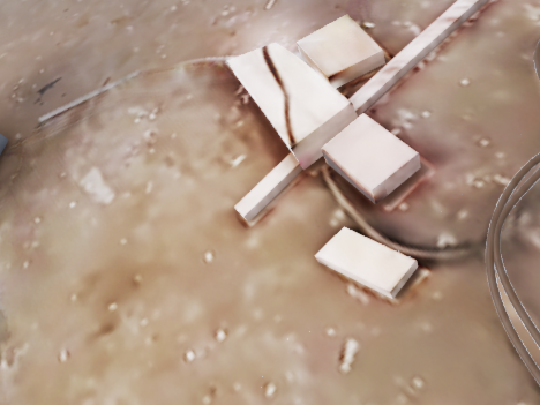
1. Is it more than 200 millimetres from the camera to the wood offcut @ (x=361, y=166)?
yes
2. please estimate depth for the surface at (x=300, y=103)
Say it as you would aloud.
four hundred fifty-six millimetres
3. Checking: how far is the surface at (x=253, y=203) from my camera right now? Say it as you would aloud.
four hundred forty-eight millimetres
4. Check whether the surface at (x=274, y=112) lies at a greater depth than the surface at (x=505, y=205).
yes
5. Could you work out the distance between the wood offcut @ (x=361, y=166) and the surface at (x=493, y=245)? Say it as you would aloud.
one hundred twenty-three millimetres
6. What's the range from the camera to the surface at (x=493, y=245)? Say it as you would aloud.
three hundred sixty millimetres
